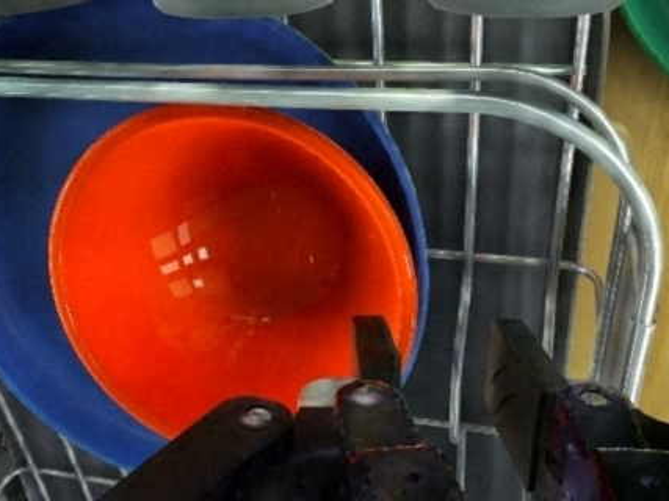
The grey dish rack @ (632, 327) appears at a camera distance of 0.181 m.
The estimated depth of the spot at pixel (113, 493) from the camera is 0.095 m.
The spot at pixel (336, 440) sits 0.119 m from the camera.
